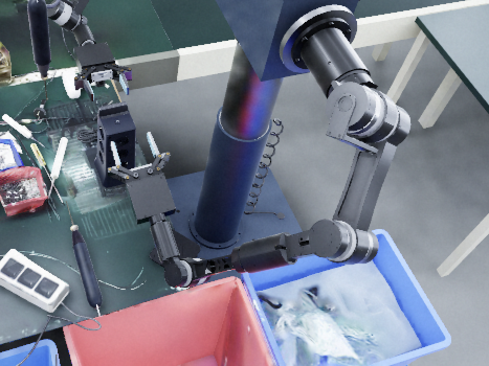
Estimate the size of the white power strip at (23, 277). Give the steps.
Physical size ≈ 17.2 cm
Opposite edges: (0, 262), (60, 302)
Size in the image = √((60 - 0)² + (302 - 262)²) = 72 px
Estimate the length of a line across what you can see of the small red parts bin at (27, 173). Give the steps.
Physical size ≈ 12.1 cm
Opposite edges: (13, 167), (28, 211)
Size in the image = √((28 - 13)² + (211 - 167)²) = 46 px
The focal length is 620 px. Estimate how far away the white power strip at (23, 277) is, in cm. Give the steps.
Depth = focal length · physical size / size in the image = 620 · 17.2 / 72 = 148.1 cm
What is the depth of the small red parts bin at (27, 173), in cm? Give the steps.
Depth = focal length · physical size / size in the image = 620 · 12.1 / 46 = 163.1 cm
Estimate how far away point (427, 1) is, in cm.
234.2
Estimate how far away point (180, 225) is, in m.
2.191
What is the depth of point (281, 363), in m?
1.531
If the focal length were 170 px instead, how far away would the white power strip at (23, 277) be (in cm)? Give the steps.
Depth = focal length · physical size / size in the image = 170 · 17.2 / 72 = 40.6 cm
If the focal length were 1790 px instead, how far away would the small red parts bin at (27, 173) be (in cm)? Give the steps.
Depth = focal length · physical size / size in the image = 1790 · 12.1 / 46 = 470.8 cm
